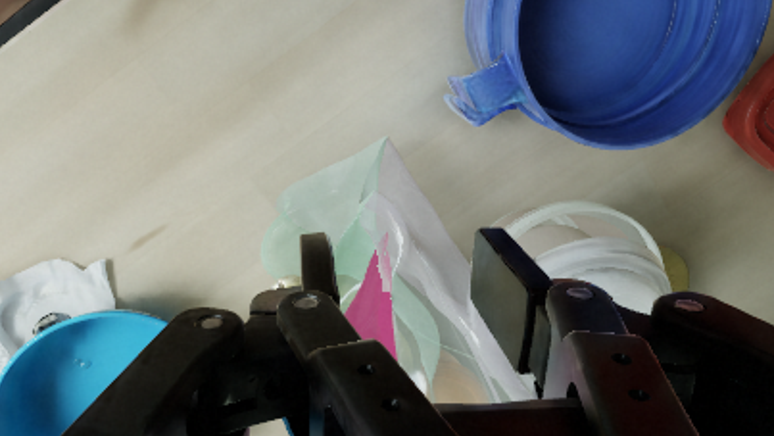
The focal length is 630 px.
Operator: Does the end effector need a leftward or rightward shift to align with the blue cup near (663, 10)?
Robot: right
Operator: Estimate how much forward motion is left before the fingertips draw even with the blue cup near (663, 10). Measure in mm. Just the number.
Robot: 153
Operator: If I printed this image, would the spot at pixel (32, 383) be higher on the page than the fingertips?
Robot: no
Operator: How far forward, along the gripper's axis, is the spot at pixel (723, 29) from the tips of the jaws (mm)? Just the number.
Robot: 126
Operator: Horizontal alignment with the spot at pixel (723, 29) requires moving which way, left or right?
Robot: right
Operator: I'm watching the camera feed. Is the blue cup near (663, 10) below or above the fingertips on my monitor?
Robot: above
